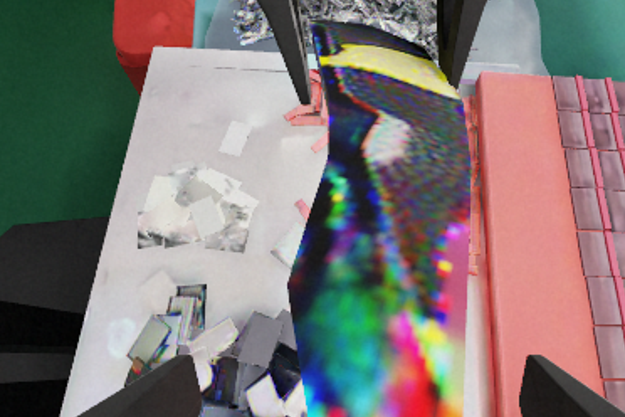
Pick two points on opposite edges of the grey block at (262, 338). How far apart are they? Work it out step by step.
Physical span ≈ 3.0 cm
Opposite edges: (252, 364), (271, 317)
Span in pixels = √((271 − 252)² + (364 − 317)²) = 51 px
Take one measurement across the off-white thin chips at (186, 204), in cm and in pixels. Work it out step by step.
Physical span ≈ 8.6 cm
Opposite edges: (136, 202), (253, 208)
Span in pixels = √((253 − 136)² + (208 − 202)²) = 117 px
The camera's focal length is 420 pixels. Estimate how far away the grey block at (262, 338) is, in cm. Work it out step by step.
Depth = focal length × physical span ÷ span in pixels = 420 × 3.0 ÷ 51 = 24.7 cm
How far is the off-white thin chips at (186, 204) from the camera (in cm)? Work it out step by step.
Depth = focal length × physical span ÷ span in pixels = 420 × 8.6 ÷ 117 = 30.9 cm
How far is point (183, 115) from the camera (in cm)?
33.0
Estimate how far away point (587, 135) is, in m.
0.301
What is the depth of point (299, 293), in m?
0.078
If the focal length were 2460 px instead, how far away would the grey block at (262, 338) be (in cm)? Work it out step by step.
Depth = focal length × physical span ÷ span in pixels = 2460 × 3.0 ÷ 51 = 144.7 cm
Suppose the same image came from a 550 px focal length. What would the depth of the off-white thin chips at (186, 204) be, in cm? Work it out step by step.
Depth = focal length × physical span ÷ span in pixels = 550 × 8.6 ÷ 117 = 40.4 cm
